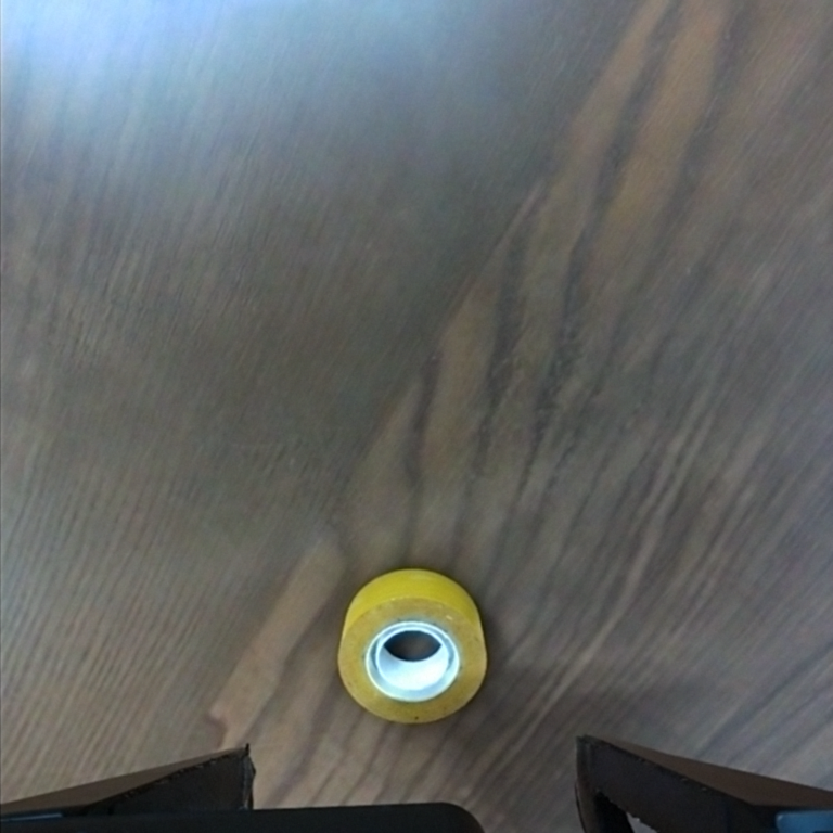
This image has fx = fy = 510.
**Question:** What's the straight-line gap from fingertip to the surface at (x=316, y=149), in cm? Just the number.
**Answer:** 18.5

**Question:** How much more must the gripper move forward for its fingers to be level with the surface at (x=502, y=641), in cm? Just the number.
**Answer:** 7.8

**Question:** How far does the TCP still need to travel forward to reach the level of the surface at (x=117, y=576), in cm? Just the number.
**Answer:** 6.8

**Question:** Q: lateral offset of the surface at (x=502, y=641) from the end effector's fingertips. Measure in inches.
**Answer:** right 1.4

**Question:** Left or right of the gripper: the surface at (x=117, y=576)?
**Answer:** left

